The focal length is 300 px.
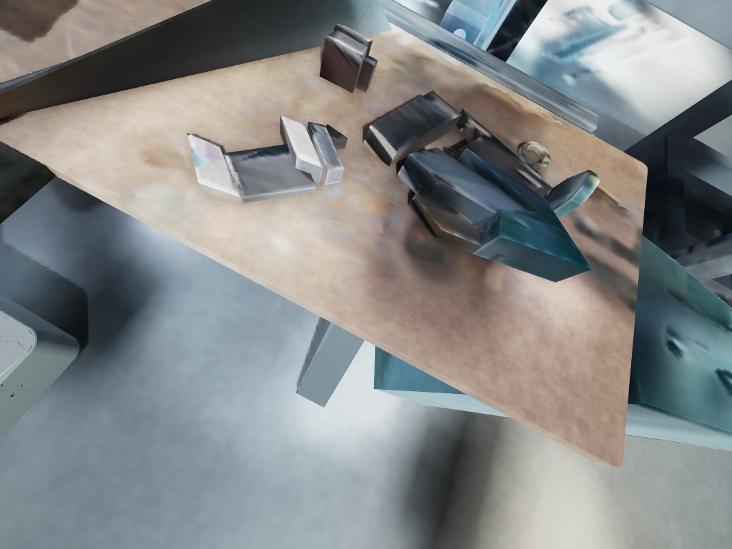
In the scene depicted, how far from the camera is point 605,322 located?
329 mm

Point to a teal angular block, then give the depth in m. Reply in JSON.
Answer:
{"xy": [524, 243], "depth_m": 0.280}

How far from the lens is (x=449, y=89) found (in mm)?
392

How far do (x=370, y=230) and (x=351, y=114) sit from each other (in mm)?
145

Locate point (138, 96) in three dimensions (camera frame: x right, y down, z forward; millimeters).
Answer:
(-218, -170, 266)

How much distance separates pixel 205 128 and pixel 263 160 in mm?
70

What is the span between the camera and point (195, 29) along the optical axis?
26.0 centimetres

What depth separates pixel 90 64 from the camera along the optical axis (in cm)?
21.9

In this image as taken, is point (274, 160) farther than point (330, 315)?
Yes

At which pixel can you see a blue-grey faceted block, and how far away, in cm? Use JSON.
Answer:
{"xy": [420, 171], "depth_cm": 29.3}

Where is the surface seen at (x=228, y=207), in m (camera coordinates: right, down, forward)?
(-0.124, -0.059, 0.255)

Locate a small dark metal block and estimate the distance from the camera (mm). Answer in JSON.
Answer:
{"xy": [350, 68], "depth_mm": 319}

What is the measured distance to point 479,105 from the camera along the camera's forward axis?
0.40 meters

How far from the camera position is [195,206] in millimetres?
246

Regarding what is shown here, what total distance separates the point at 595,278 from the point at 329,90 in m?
0.36

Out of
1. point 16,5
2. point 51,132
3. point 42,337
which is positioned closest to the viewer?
point 51,132

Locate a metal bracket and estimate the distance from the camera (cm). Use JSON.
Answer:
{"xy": [305, 147], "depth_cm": 27.0}

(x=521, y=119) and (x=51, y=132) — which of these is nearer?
(x=51, y=132)

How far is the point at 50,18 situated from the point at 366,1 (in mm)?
334

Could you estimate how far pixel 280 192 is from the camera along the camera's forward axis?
10.40 inches

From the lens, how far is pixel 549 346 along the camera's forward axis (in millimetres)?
300
